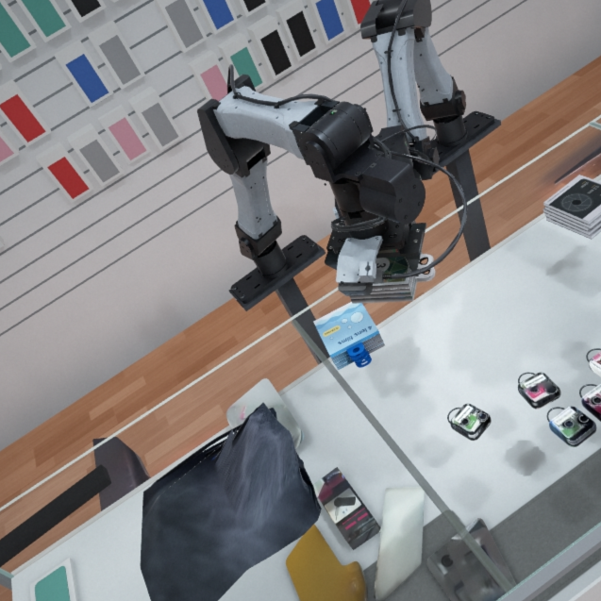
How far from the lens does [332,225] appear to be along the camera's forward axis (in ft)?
2.540

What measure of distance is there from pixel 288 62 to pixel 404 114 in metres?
1.522

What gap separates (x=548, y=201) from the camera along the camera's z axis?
1041mm

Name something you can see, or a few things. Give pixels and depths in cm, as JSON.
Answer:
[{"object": "dark crumpled cloth", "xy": [202, 539], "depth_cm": 84.8}]

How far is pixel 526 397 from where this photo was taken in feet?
2.735

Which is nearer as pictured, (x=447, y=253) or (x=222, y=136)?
(x=447, y=253)

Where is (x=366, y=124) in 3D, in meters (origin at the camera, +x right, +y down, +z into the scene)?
(0.080, -0.214, 0.710)

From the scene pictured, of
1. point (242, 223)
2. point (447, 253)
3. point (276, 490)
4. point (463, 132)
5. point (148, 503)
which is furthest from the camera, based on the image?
point (463, 132)

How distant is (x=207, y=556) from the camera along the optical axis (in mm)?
826

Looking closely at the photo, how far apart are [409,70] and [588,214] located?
0.386m

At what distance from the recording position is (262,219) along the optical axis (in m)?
1.080

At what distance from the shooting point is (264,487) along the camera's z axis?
2.747 ft

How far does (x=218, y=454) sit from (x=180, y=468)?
0.080 metres

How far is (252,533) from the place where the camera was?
822mm

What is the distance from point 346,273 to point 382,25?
0.501m

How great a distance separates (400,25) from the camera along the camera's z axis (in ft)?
3.094

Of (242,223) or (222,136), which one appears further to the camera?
(242,223)

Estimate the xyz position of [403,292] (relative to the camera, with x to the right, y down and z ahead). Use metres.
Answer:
(0.147, -0.012, 0.839)
